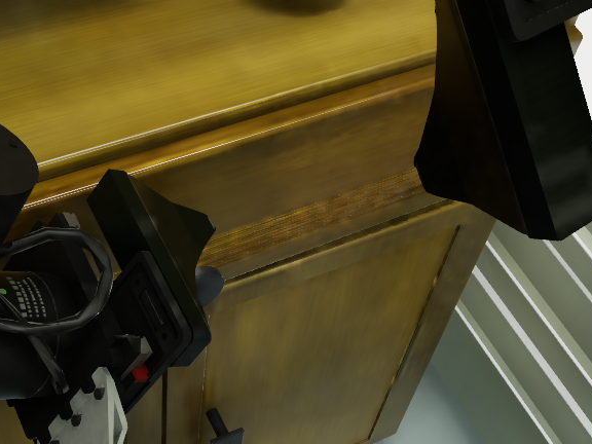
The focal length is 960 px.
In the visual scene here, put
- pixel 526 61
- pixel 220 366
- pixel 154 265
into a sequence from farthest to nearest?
1. pixel 220 366
2. pixel 154 265
3. pixel 526 61

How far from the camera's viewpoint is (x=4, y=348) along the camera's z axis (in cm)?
40.3

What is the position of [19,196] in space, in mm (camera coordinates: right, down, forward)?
(-99, -9, 346)

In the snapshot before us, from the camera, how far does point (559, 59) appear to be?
0.231 meters

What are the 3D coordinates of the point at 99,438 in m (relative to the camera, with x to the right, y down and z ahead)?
(-0.082, 0.090, 0.405)

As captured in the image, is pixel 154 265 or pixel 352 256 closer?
pixel 154 265

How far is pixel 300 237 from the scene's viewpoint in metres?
0.646

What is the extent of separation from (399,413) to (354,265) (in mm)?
376

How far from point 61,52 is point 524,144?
37.2 centimetres

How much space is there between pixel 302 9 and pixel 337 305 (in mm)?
267

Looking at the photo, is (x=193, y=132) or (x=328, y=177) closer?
(x=193, y=132)

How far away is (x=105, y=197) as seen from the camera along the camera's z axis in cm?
46.1

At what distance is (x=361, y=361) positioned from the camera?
88.4cm

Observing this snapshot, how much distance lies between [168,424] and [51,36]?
0.361 metres

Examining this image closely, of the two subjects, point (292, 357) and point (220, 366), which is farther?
point (292, 357)

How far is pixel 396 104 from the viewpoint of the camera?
1.890 feet

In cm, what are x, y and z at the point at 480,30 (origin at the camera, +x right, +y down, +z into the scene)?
(4.3, -4.5, 22.4)

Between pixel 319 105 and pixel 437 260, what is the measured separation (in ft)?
0.896

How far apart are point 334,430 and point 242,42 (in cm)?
54.6

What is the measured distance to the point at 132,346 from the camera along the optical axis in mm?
415

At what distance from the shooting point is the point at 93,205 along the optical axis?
1.534 ft

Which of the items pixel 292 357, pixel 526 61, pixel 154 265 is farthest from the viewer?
pixel 292 357

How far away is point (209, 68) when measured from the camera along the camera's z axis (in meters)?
0.548
